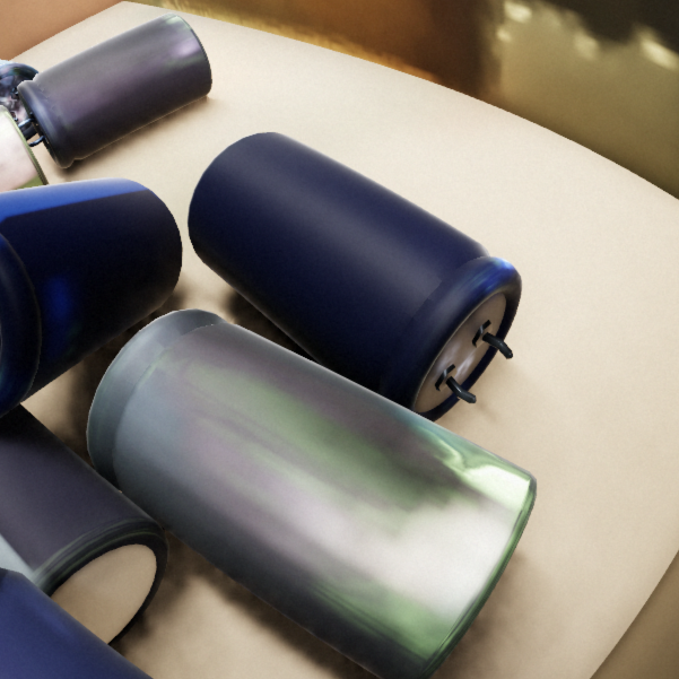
- depth to the shiny grey-green capacitor at (x=279, y=512): 6.5cm
- the navy blue capacitor at (x=428, y=338) z-depth: 8.1cm
- dist the shiny grey-green capacitor at (x=279, y=512) to the navy blue capacitor at (x=428, y=338): 3.3cm
- the spot at (x=77, y=186) range from camera: 9.4cm
- camera range to the spot at (x=579, y=145): 16.0cm
